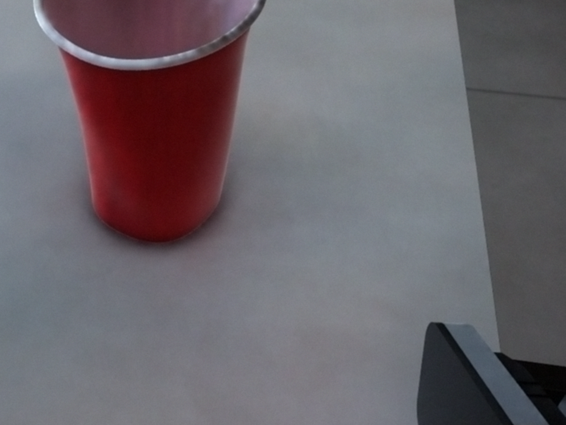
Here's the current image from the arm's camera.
[INFO] the red cup @ (167, 105) left/right of gripper: left
[INFO] the spot at pixel (31, 363) left or right of hand: left
[INFO] Wrist image vertical direction from the gripper axis for the red cup @ (167, 105): up
